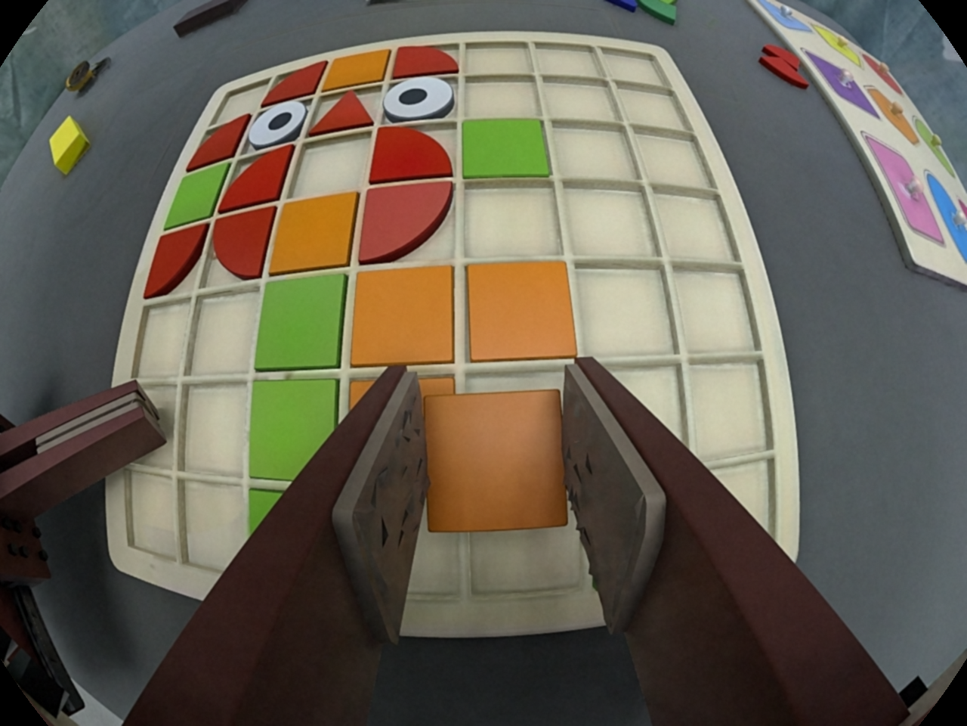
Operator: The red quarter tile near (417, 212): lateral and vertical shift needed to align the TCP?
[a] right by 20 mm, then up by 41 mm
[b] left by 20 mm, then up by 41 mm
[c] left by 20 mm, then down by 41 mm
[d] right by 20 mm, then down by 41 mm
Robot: b
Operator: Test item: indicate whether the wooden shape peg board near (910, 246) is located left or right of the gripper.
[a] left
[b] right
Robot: b
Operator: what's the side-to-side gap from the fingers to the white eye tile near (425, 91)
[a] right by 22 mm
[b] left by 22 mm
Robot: b
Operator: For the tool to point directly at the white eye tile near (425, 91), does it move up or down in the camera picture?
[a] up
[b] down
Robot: a
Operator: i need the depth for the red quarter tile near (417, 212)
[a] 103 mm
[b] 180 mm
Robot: a
